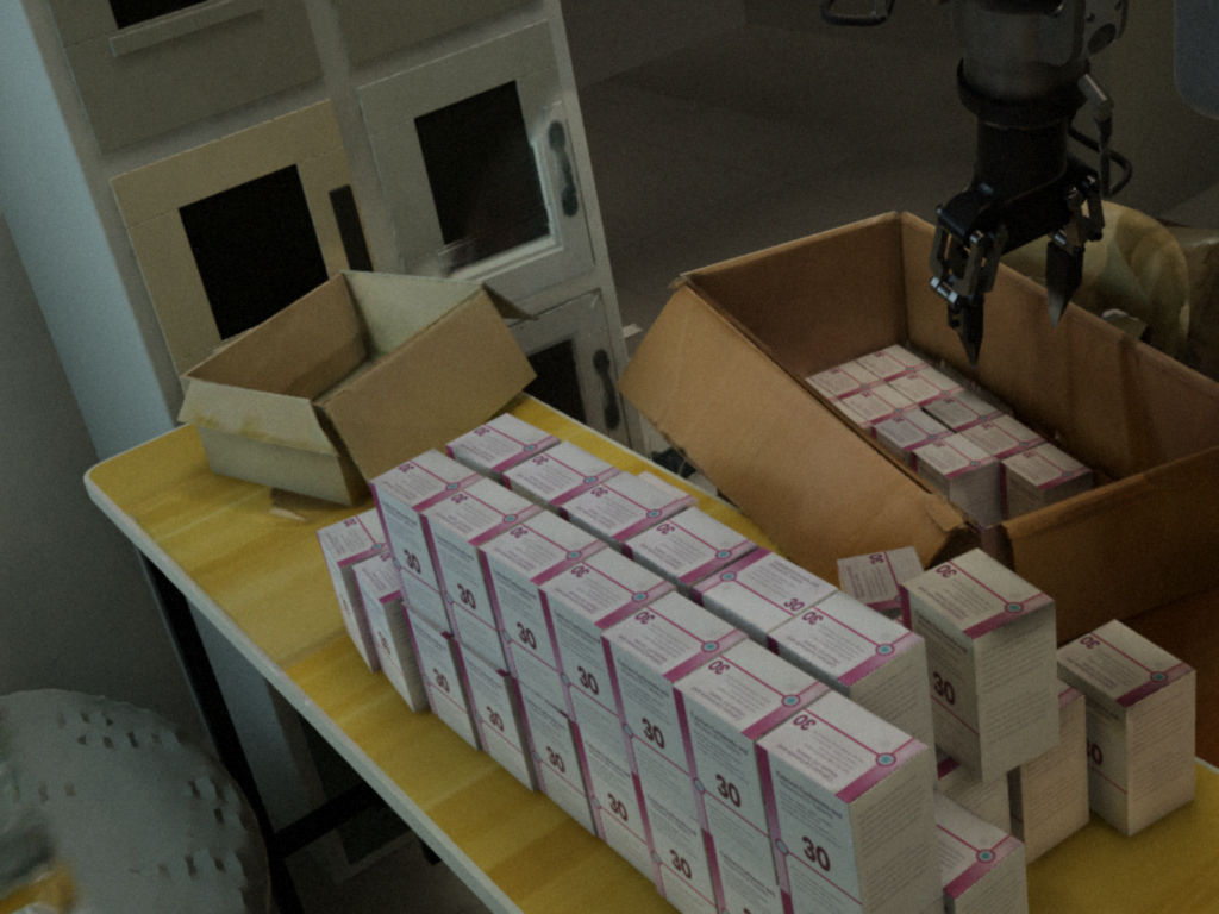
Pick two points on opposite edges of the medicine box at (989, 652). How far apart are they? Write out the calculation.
True size ≈ 11.2 cm
Opposite edges: (963, 554), (1019, 765)
Size in the image = √((1019 − 963)² + (765 − 554)²) = 218 px
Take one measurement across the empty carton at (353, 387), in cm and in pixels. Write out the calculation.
True size ≈ 30.1 cm
Opposite edges: (223, 474), (497, 291)
Size in the image = √((497 − 223)² + (474 − 291)²) = 329 px
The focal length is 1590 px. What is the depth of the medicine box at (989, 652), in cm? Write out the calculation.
Distance from the camera = focal length × true size / size in the image = 1590 × 11.2 / 218 = 81.7 cm
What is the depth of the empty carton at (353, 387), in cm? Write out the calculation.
Distance from the camera = focal length × true size / size in the image = 1590 × 30.1 / 329 = 145.5 cm
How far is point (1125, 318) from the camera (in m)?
2.205
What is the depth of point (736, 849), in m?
0.804
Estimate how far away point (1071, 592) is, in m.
1.090
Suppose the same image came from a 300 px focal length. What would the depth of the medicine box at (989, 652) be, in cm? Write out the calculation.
Distance from the camera = focal length × true size / size in the image = 300 × 11.2 / 218 = 15.4 cm
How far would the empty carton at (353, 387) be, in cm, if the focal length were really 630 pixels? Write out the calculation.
Distance from the camera = focal length × true size / size in the image = 630 × 30.1 / 329 = 57.6 cm
